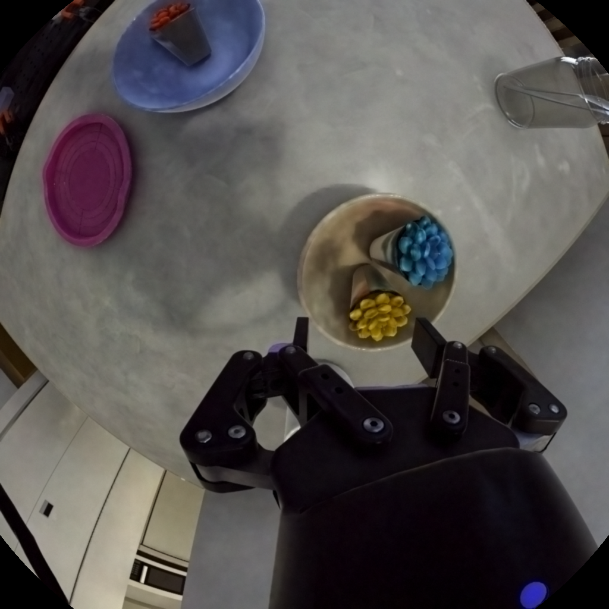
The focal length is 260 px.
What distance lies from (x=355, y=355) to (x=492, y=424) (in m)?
0.285

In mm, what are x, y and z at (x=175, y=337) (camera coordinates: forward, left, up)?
(338, 182, -46)

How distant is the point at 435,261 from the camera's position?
0.199 m

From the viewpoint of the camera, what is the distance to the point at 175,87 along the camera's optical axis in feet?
0.627

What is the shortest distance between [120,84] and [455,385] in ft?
1.091

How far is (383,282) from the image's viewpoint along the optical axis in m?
0.241

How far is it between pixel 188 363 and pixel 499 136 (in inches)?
20.86

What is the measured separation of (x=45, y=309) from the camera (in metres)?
0.318

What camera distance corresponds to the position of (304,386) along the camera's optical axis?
93 mm

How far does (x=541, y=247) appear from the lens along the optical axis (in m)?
0.276

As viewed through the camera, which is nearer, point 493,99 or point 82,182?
point 493,99

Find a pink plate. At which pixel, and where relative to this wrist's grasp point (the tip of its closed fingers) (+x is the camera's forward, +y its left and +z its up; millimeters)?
(92, 177), offset (66, 311, 178)

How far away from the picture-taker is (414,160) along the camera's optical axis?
24.0 centimetres

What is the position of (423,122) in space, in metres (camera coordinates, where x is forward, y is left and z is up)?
(0.220, -0.131, 0.199)

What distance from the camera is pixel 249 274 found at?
299 millimetres

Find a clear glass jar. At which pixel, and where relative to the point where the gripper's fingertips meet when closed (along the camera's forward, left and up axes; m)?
(511, 91), offset (-0.009, -0.195, 0.253)

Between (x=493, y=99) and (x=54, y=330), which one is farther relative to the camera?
(x=54, y=330)

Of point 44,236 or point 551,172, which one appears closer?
point 551,172

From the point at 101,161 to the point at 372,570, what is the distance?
1.299ft
